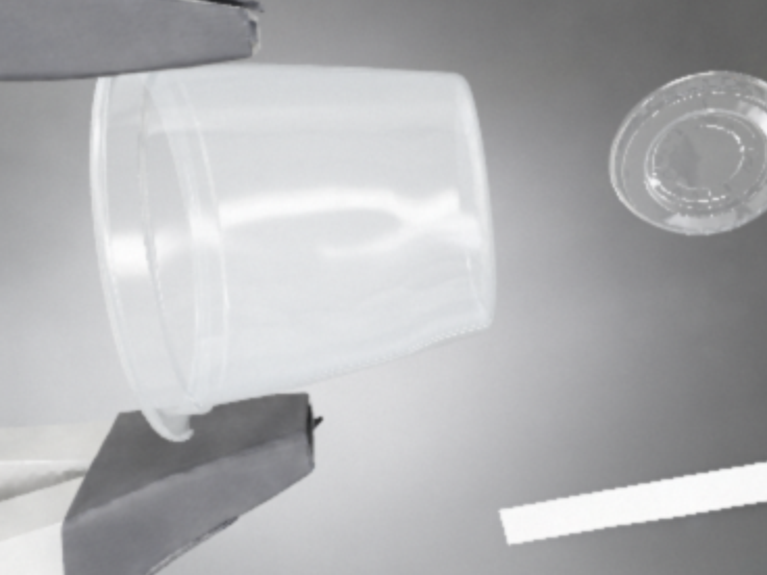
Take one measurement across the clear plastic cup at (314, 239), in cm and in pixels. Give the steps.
True size ~ 3.6 cm
Endpoints: (98, 264), (491, 219)
Apparent size = sqrt((491 - 98)**2 + (264 - 219)**2) = 396 px
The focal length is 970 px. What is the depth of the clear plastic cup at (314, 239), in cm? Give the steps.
Distance from the camera = focal length * true size / apparent size = 970 * 3.6 / 396 = 8.8 cm
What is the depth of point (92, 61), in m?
0.09
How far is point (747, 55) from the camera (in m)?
0.27
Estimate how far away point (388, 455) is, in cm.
27.9
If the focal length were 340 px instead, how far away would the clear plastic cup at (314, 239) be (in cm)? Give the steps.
Distance from the camera = focal length * true size / apparent size = 340 * 3.6 / 396 = 3.1 cm
